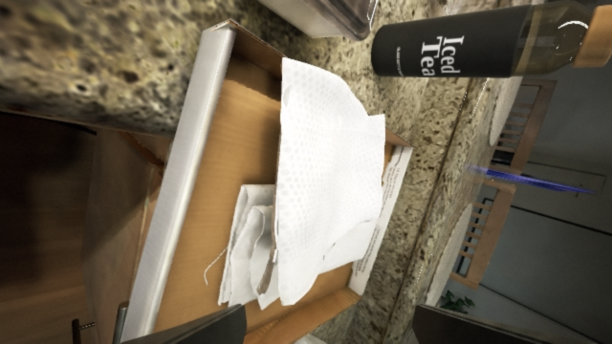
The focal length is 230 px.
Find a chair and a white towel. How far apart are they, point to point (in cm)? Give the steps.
Chair: at (535, 125), depth ≈ 115.8 cm
White towel: at (337, 152), depth ≈ 23.6 cm
Difference across the image ≈ 113.1 cm
Depth difference = 115.8 - 23.6 = 92.2 cm
Distance = √(difference across the image² + depth difference²) = √(113.1² + 92.2²) = 145.9 cm
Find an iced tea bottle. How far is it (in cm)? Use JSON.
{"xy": [551, 40], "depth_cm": 21.3}
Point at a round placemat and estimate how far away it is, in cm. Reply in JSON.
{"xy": [505, 91], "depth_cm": 55.4}
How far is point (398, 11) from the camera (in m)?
0.355
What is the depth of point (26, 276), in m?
0.765
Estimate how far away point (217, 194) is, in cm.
21.9
